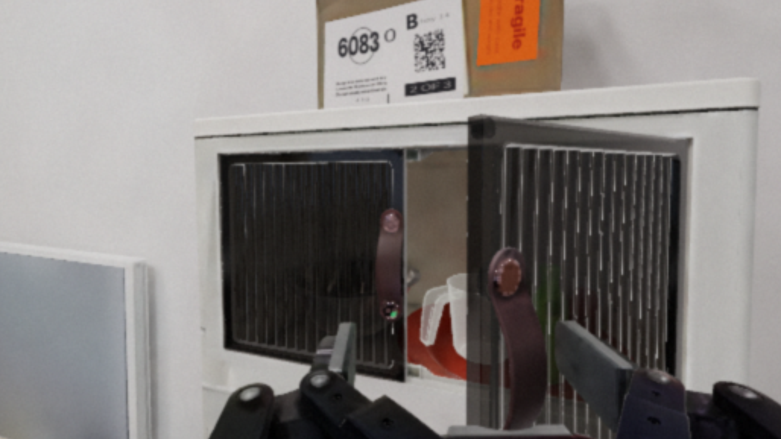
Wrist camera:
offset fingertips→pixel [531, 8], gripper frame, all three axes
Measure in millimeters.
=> 111 millimetres to the right; 225 millimetres up; 166 millimetres forward.
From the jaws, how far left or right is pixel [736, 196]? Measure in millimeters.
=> 196 millimetres to the right.
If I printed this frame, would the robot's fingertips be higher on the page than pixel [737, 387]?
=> Yes.
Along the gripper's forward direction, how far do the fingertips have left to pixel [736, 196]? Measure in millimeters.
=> 55 millimetres.
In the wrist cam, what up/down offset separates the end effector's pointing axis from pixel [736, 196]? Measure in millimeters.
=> 58 millimetres up.
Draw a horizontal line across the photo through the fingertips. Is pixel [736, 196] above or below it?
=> Above.
